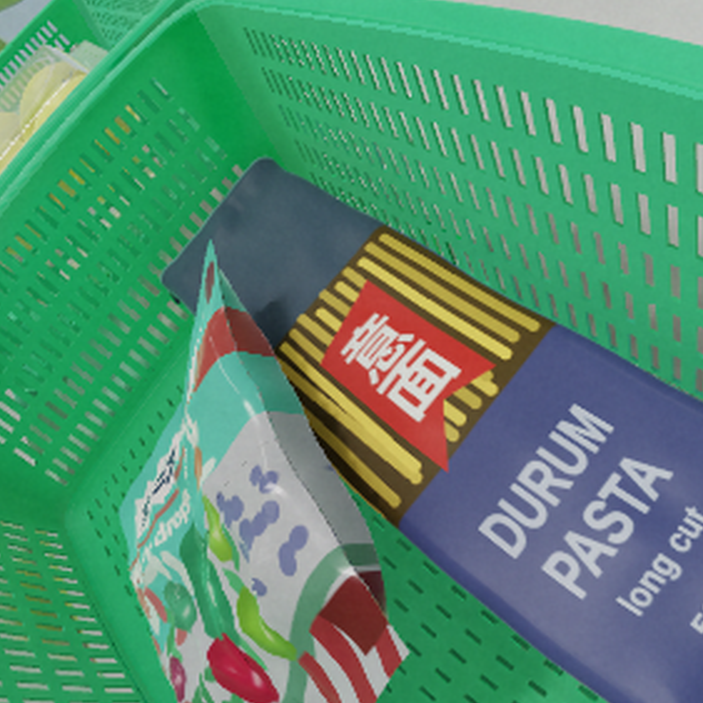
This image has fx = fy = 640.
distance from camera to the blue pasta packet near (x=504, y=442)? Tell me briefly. The blue pasta packet near (x=504, y=442) sits about 150mm away.
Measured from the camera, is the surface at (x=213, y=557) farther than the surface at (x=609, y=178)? Yes.
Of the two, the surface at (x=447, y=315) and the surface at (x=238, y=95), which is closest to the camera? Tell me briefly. The surface at (x=447, y=315) is closest.
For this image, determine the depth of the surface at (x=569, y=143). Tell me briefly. 129mm or so.
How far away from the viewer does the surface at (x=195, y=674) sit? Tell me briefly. 184mm, roughly.
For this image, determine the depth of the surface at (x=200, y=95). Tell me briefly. About 261mm.
